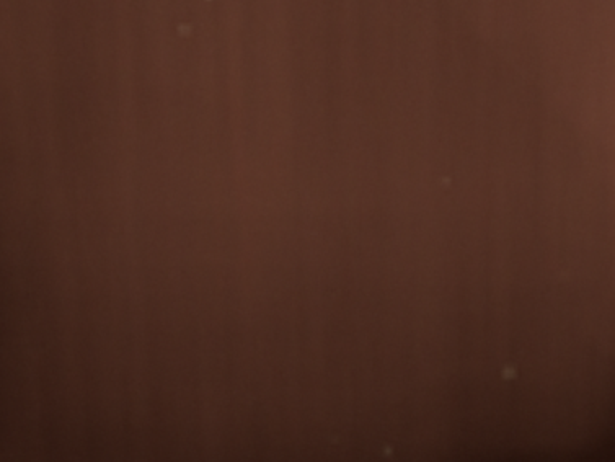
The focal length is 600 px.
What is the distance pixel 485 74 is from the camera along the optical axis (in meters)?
0.049

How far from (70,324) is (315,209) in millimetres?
23

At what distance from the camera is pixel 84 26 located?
5.1 centimetres

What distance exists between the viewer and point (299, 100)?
50 millimetres

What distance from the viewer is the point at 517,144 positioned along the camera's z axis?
0.159 feet

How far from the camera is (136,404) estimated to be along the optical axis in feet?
0.171

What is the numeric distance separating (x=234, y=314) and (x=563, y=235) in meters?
0.028

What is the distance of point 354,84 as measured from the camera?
0.162 ft

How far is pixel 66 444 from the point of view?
5.3 cm

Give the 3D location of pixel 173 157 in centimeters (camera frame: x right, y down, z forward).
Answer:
(-1.1, -0.6, 5.1)

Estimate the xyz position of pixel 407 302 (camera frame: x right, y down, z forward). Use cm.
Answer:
(0.8, 0.6, 5.0)

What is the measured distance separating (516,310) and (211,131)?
2.9 cm

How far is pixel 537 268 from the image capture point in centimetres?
4.9

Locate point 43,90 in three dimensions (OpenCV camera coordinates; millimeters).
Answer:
(-21, -11, 52)

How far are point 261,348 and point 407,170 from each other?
0.063 feet

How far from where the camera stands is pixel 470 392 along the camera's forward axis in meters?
0.049
